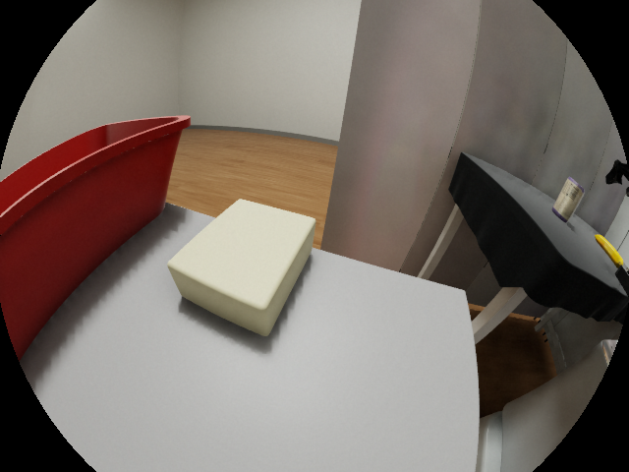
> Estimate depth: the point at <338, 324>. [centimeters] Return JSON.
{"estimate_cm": 9.6}
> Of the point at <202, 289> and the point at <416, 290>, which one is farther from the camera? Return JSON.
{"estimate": "point at <416, 290>"}
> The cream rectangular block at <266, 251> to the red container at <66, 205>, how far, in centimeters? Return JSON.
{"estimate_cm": 10.9}
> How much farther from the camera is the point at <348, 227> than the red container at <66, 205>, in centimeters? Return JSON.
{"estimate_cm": 89.0}
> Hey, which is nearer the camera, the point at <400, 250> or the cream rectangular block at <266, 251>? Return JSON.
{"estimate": "cream rectangular block at <266, 251>"}
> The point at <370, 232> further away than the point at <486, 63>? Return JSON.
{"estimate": true}
